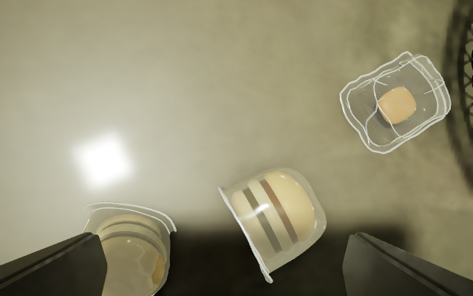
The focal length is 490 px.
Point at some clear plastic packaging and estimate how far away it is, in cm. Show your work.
Location: (388, 103)
Opposite edges: (353, 127), (440, 74)
Span in pixels = √((440 − 353)² + (127 − 74)²) = 102 px
Real span ≈ 3.8 cm
Depth = focal length × real span / span in pixels = 490 × 3.8 / 102 = 18.3 cm
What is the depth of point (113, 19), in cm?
19.3
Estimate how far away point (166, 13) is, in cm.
19.6
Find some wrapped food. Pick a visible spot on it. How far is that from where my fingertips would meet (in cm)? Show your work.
Where the fingertips would meet: at (224, 248), depth ≈ 10.1 cm
Wrapped food: at (299, 219), depth ≈ 16.3 cm
Ahead = object depth − fingertip depth = 16.3 − 10.1 = 6.2 cm
Right of the fingertips ≈ 2.3 cm
Down from the fingertips ≈ 0.3 cm
Distance = √(ahead² + right² + down²) = √(6.2² + 2.3² + 0.3²) = 6.6 cm
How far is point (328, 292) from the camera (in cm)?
19.4
